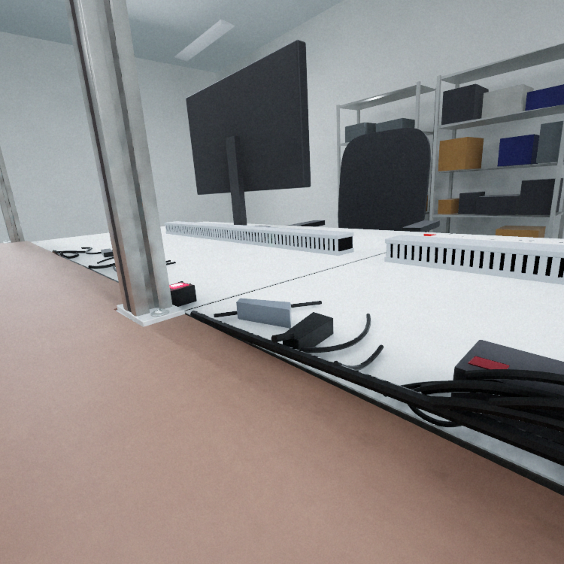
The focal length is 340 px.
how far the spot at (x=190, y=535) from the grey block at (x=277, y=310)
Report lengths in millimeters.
221 mm

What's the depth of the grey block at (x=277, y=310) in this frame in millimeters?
332 mm

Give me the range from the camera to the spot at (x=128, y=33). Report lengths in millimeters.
303 mm

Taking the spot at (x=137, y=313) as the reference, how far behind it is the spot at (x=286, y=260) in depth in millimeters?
305 mm

